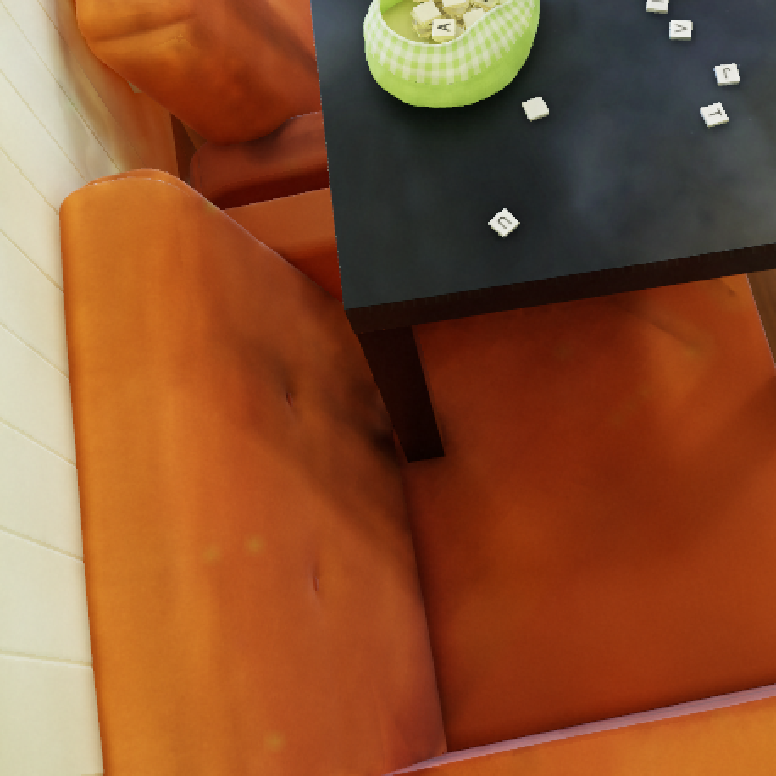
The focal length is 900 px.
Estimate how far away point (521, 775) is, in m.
0.84
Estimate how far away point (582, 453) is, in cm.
115.0
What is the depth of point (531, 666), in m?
1.08
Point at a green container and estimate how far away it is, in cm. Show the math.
Position in the image: (397, 53)
Opposite edges: (364, 38), (540, 12)
Size in pixels = √((540 - 364)² + (38 - 12)²) = 178 px
Physical size ≈ 15.4 cm
Distance from the camera = focal length · physical size / size in pixels = 900 · 15.4 / 178 = 77.9 cm
